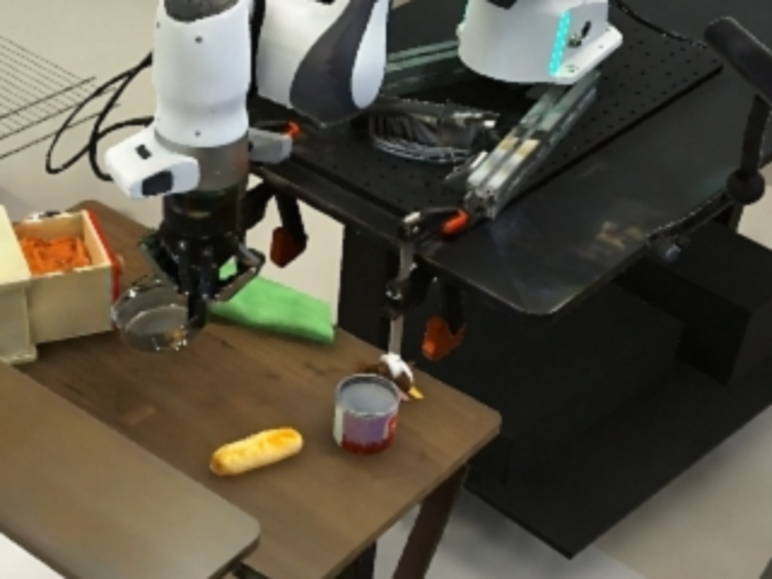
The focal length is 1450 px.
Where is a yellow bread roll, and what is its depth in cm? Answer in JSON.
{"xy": [237, 452], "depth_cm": 145.2}
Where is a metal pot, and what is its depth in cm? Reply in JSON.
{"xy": [167, 326], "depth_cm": 152.4}
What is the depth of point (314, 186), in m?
1.733
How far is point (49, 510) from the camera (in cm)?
123.5
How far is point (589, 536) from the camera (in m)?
2.190
